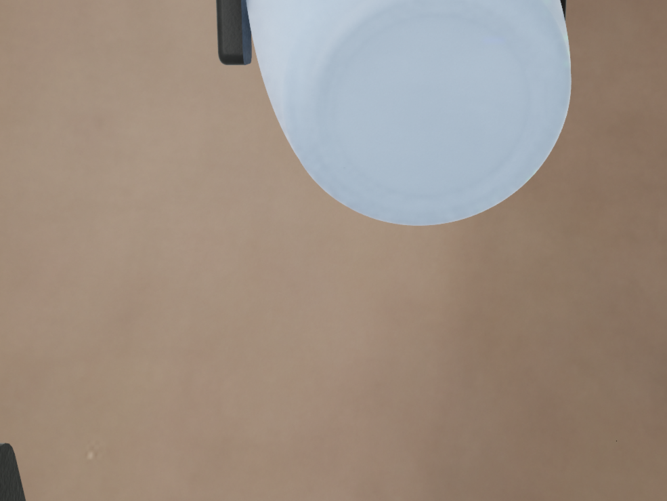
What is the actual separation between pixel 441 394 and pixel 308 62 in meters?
0.324

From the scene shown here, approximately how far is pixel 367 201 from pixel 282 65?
0.031 meters

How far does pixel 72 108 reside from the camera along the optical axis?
503mm

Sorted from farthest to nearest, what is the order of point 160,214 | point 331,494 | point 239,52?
point 160,214
point 331,494
point 239,52

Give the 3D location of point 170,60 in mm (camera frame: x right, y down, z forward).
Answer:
(-88, -102, 509)

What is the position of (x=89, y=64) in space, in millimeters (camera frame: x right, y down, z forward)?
(-132, -100, 509)

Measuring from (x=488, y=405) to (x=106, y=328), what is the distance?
0.196 metres

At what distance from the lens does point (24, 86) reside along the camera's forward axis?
506 mm

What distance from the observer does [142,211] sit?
0.491 m

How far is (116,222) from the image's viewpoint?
1.608 feet

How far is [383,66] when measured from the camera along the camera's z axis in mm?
170

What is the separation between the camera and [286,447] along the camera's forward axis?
1.527ft

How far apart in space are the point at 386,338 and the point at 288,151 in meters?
0.112

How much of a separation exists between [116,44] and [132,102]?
35mm

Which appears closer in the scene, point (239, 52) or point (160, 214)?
point (239, 52)

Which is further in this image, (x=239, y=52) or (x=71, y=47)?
(x=71, y=47)

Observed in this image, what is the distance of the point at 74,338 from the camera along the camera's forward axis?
478 mm

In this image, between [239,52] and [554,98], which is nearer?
[554,98]

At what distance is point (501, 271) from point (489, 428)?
0.080m

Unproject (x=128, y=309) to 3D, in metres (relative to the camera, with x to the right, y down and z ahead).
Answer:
(-0.104, 0.030, 0.481)

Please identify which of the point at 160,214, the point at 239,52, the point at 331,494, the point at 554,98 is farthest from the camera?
the point at 160,214

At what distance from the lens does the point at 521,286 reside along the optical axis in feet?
1.577

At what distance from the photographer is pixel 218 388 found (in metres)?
0.472
